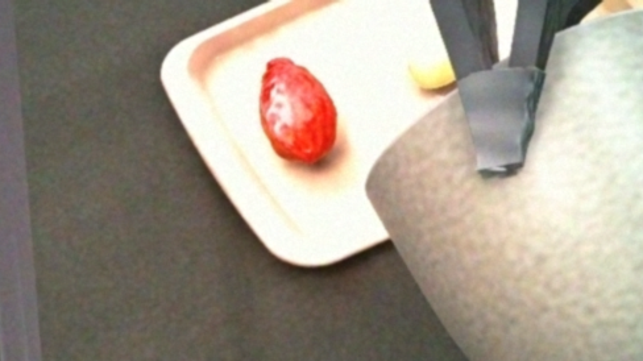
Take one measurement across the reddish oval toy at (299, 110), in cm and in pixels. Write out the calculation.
Physical span ≈ 3.4 cm
Opposite edges: (259, 110), (335, 110)
Apparent span = 335 - 259 = 76 px
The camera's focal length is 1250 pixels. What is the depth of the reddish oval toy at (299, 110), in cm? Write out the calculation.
Depth = focal length * physical span / apparent span = 1250 * 3.4 / 76 = 55.9 cm
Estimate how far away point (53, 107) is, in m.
0.600
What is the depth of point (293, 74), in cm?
55.1
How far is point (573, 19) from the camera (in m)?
0.388
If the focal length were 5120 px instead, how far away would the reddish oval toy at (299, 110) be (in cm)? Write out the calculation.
Depth = focal length * physical span / apparent span = 5120 * 3.4 / 76 = 229.1 cm
